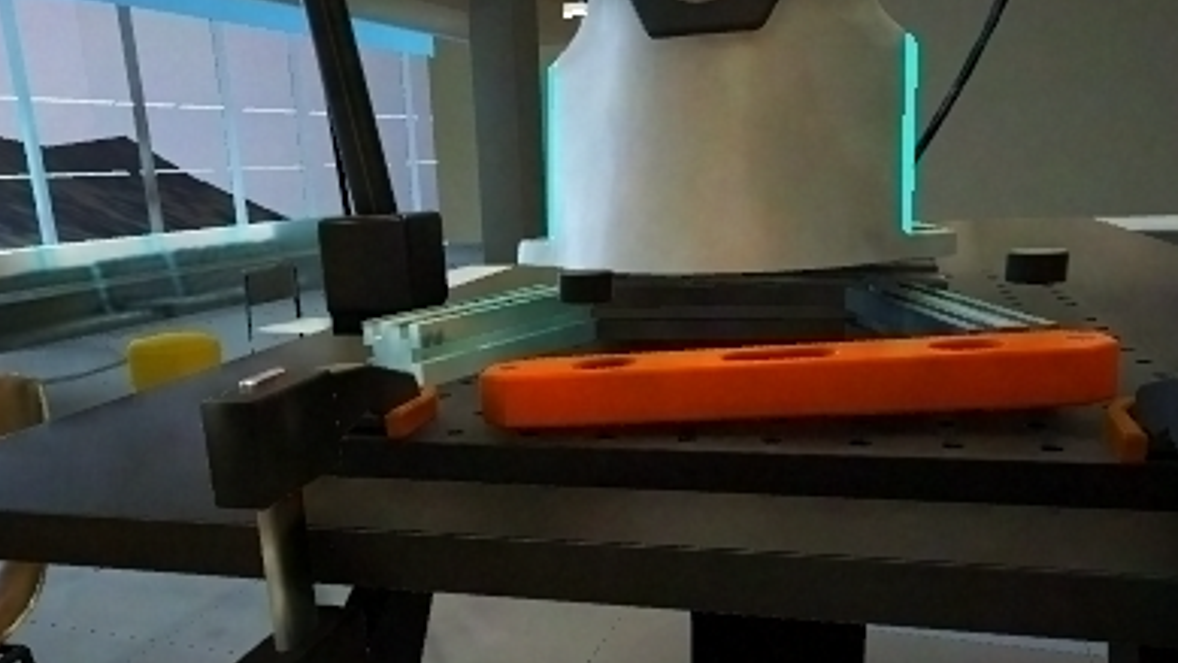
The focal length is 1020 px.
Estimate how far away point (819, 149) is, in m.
0.38
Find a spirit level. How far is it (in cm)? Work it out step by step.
Pixel: (940, 364)
Endpoints: (481, 392), (1117, 366)
Apparent size = √((1117 − 481)² + (392 − 366)²) = 637 px
True size ≈ 18.6 cm
Depth = focal length × true size ÷ apparent size = 1020 × 18.6 ÷ 637 = 29.8 cm
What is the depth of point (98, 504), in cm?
32.0
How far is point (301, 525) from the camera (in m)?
0.28
